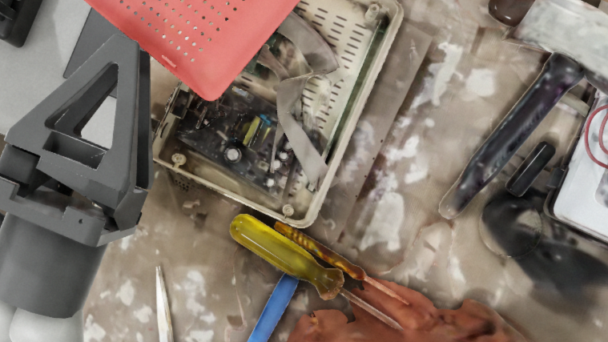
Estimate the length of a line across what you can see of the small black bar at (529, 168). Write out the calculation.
True size ≈ 5.3 cm
Opposite edges: (511, 193), (550, 143)
Size in pixels = sqrt((550 - 511)^2 + (193 - 143)^2) = 63 px
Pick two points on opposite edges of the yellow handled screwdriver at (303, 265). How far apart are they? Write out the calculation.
True size ≈ 16.5 cm
Opposite edges: (233, 219), (400, 330)
Size in pixels = sqrt((400 - 233)^2 + (330 - 219)^2) = 201 px
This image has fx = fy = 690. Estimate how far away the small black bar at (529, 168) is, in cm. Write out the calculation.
Depth = focal length * true size / size in pixels = 690 * 5.3 / 63 = 58.0 cm
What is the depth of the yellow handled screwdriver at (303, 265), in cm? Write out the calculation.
Depth = focal length * true size / size in pixels = 690 * 16.5 / 201 = 56.6 cm
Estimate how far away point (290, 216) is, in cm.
59.9
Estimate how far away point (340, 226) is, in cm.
59.8
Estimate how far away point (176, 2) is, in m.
0.38
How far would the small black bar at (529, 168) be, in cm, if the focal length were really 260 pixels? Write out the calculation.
Depth = focal length * true size / size in pixels = 260 * 5.3 / 63 = 21.9 cm
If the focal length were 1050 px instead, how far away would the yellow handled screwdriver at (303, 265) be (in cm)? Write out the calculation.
Depth = focal length * true size / size in pixels = 1050 * 16.5 / 201 = 86.2 cm
